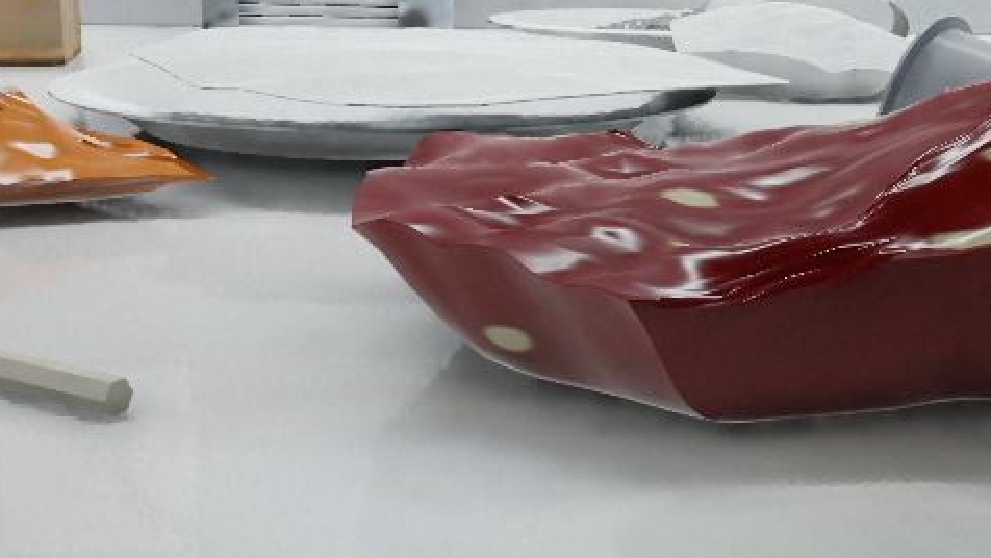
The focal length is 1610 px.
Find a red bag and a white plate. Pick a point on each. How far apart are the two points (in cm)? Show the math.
Red bag: pixel (921, 230), depth: about 23.9 cm
White plate: pixel (265, 98), depth: about 57.7 cm
Offset in the image plane: about 17.0 cm
Depth offset = 57.7 - 23.9 = 33.8 cm
Distance = sqrt(offset in the image plane^2 + depth offset^2) = sqrt(17.0^2 + 33.8^2) = 37.8 cm
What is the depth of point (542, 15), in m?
0.831
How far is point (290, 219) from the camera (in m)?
0.383
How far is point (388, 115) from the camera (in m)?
0.541
